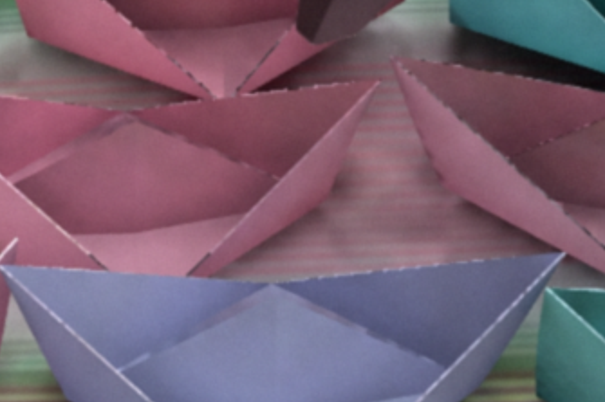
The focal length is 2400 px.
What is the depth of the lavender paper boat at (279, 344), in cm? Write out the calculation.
Actual span ≈ 6.3 cm
Edge pixels: (41, 350), (511, 339)
Span in the image = √((511 − 41)² + (350 − 339)²) = 470 px
Distance from the camera = focal length × actual span / span in the image = 2400 × 6.3 / 470 = 32.2 cm
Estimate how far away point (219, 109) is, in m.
0.37
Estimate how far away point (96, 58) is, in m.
0.40
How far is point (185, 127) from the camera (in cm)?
37.8
